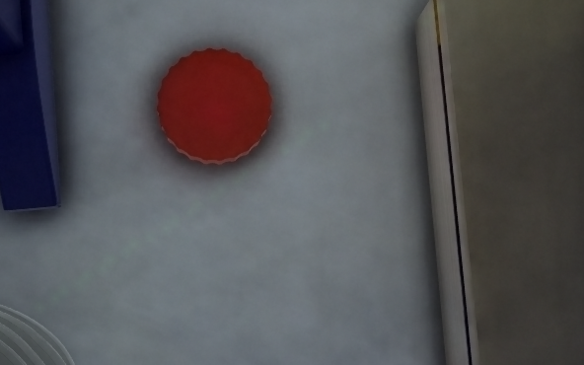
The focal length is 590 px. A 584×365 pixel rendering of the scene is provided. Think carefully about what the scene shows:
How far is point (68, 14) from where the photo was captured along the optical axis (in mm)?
168

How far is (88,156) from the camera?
0.16 m

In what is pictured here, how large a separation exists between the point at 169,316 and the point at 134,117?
0.06m

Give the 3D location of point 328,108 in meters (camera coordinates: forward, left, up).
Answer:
(0.175, -0.010, 0.022)

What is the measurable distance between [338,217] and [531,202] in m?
0.05

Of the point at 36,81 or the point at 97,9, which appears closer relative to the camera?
the point at 36,81

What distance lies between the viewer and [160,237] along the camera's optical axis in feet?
0.54

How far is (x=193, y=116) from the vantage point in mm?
163

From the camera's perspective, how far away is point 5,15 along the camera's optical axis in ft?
0.43

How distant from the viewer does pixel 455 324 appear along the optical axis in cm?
15.9

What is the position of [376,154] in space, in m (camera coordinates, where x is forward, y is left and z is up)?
(0.176, -0.024, 0.008)

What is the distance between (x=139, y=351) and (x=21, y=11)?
0.10 metres

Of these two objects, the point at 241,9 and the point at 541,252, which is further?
the point at 241,9

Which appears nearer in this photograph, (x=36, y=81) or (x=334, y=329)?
(x=36, y=81)

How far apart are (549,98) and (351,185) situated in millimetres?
55

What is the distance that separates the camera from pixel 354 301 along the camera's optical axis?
169mm

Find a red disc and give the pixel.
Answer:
(192, 96)

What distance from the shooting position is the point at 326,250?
170 mm
